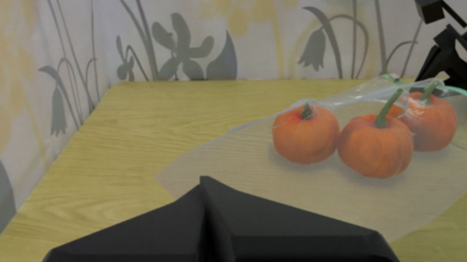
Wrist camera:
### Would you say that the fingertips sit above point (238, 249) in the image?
yes

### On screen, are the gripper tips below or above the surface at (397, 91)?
below

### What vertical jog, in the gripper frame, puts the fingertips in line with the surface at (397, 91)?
down: 6.4 centimeters

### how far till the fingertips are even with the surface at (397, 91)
34.9 centimeters

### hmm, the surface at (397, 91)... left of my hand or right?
right

